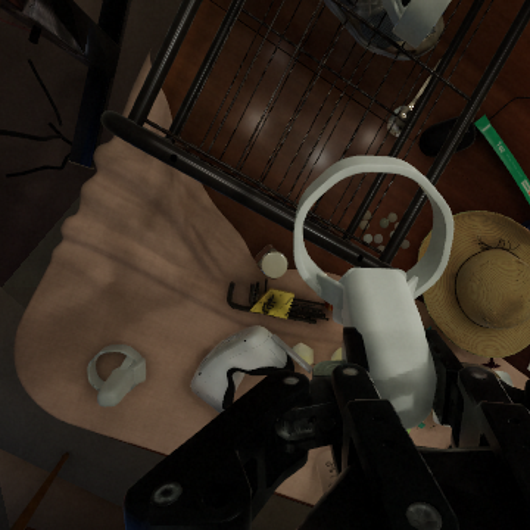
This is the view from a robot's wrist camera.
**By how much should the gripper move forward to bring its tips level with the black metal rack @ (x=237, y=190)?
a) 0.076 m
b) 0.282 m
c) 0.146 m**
c) 0.146 m

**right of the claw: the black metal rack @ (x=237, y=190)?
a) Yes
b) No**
b) No

